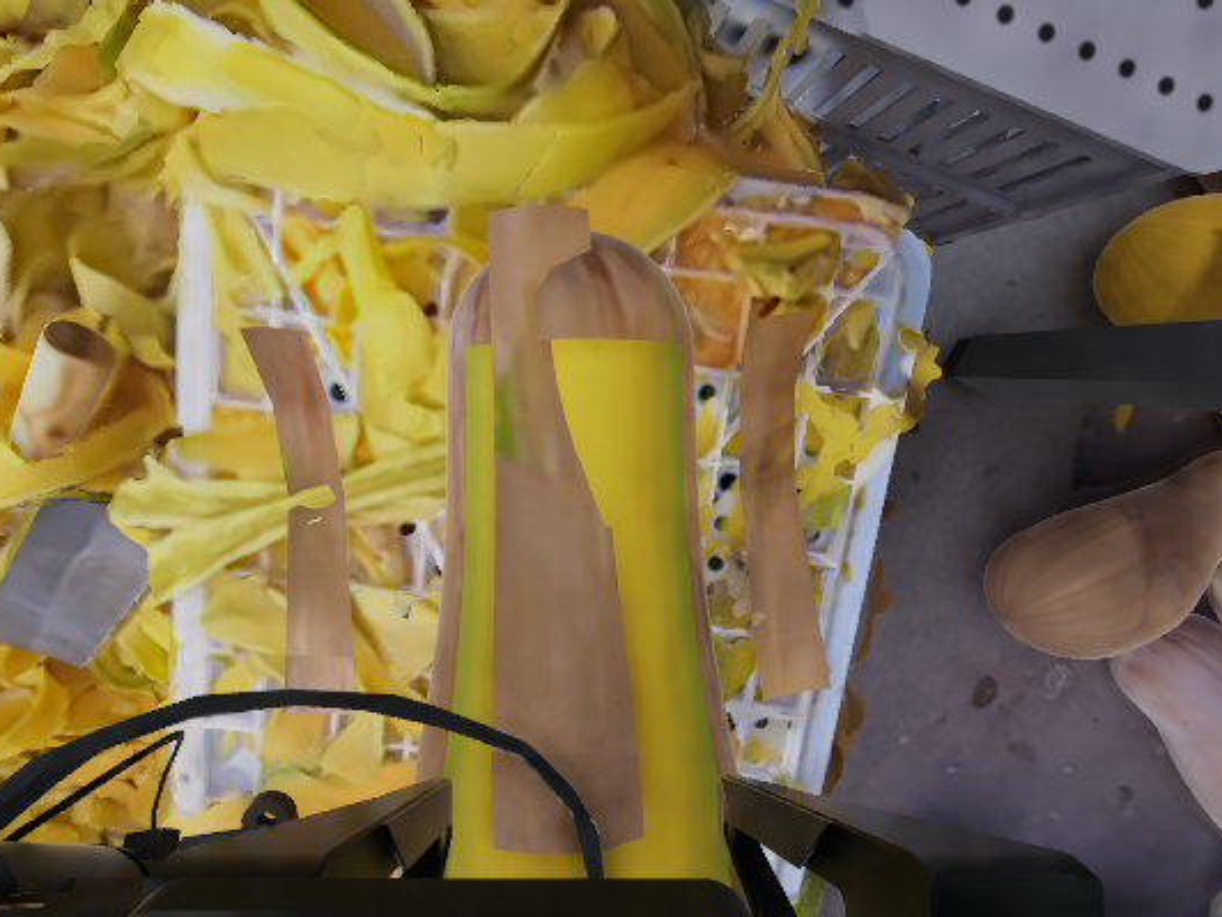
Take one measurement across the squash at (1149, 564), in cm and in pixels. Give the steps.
Actual size ≈ 12.1 cm
Edge pixels: (1121, 494), (1174, 627)
Size in pixels = √((1174 − 1121)² + (627 − 494)²) = 143 px
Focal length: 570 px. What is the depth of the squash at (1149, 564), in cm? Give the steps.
Distance from the camera = focal length × actual size ÷ size in pixels = 570 × 12.1 ÷ 143 = 48.2 cm
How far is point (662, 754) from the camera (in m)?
0.18
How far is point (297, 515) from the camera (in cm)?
27.4
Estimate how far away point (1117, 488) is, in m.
0.57
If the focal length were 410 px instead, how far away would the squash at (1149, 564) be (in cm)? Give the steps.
Distance from the camera = focal length × actual size ÷ size in pixels = 410 × 12.1 ÷ 143 = 34.7 cm
